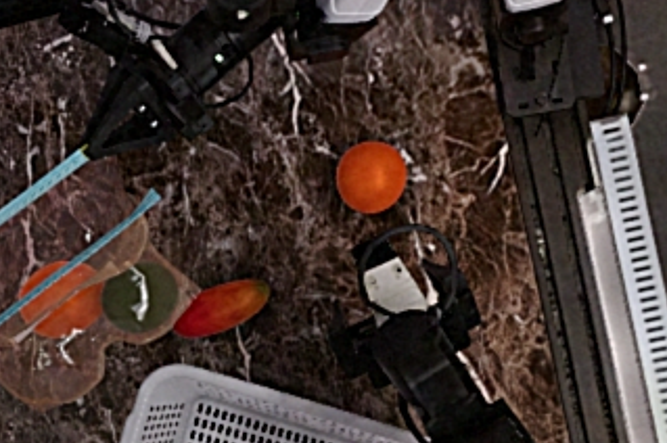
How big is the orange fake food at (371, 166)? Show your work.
Physical size ≈ 7.4 cm
Endpoints: (371, 142), (371, 213)
Size in pixels = 213 - 142 = 71 px
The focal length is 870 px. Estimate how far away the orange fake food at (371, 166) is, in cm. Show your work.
Distance = focal length · physical size / size in pixels = 870 · 7.4 / 71 = 90.7 cm
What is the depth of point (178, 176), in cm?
99.8
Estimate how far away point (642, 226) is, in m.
0.928
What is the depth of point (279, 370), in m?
0.982
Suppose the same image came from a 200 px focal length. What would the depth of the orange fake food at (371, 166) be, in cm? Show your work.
Distance = focal length · physical size / size in pixels = 200 · 7.4 / 71 = 20.8 cm
